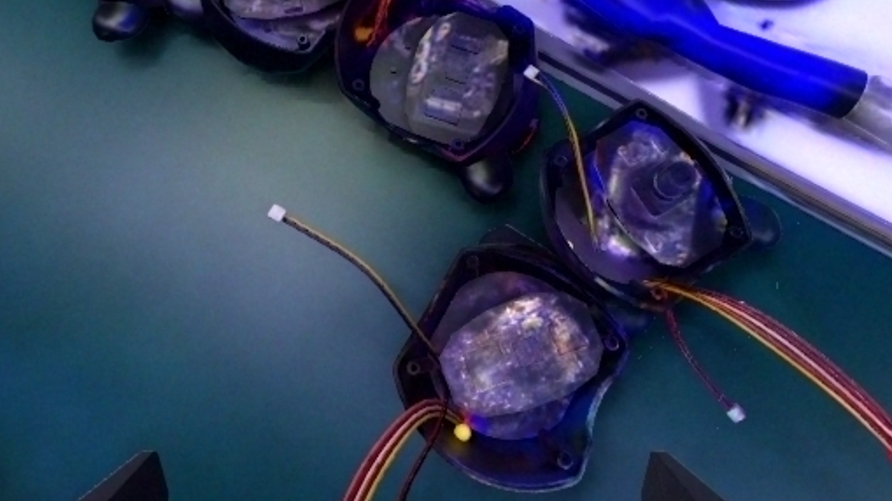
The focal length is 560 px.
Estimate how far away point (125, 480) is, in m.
0.101
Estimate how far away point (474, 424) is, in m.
0.230
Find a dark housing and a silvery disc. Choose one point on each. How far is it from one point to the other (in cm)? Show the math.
Dark housing: pixel (570, 167), depth ~ 25.6 cm
Silvery disc: pixel (521, 338), depth ~ 22.6 cm
Offset in the image plane ~ 7.6 cm
Depth offset = 25.6 - 22.6 = 3.0 cm
Straight-line distance = sqrt(offset in the image plane**2 + depth offset**2) = sqrt(7.6**2 + 3.0**2) = 8.2 cm
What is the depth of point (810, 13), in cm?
28.2
